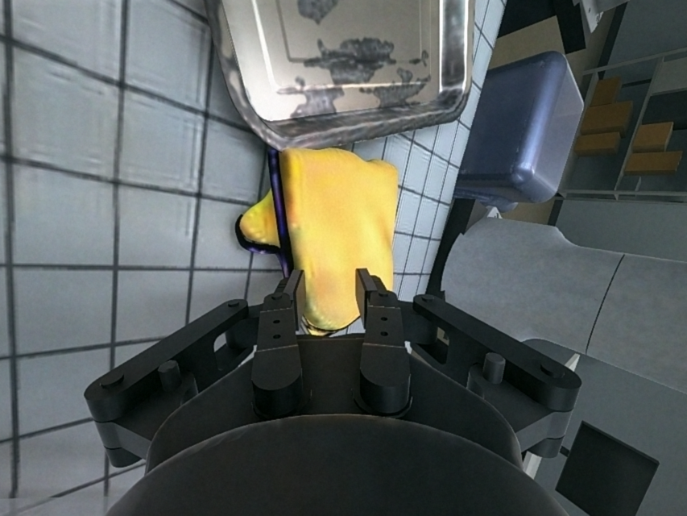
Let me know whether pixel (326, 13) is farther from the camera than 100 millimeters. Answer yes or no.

yes

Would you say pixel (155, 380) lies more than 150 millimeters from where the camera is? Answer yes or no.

no

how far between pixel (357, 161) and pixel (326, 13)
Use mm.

100 millimeters

